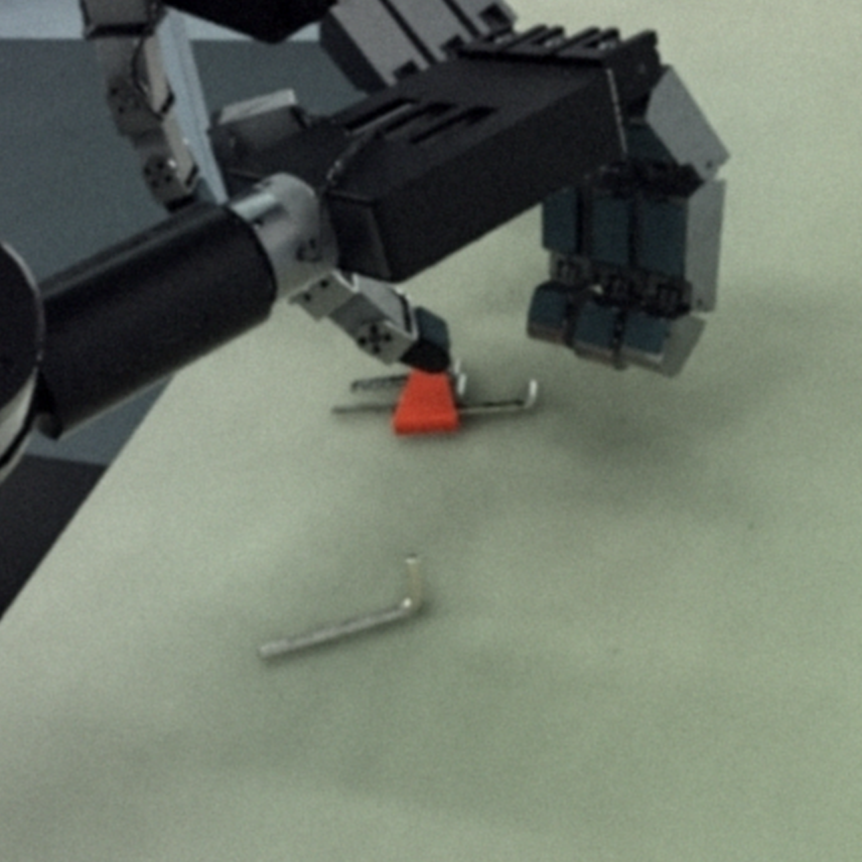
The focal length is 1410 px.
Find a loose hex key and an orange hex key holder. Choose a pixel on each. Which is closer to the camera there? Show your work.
Loose hex key: pixel (339, 631), depth ≈ 57.8 cm
Orange hex key holder: pixel (423, 389), depth ≈ 69.1 cm
Comparison: 57.8 < 69.1
Answer: loose hex key
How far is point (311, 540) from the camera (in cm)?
63.0
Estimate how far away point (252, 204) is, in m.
0.503
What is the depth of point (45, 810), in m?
0.534
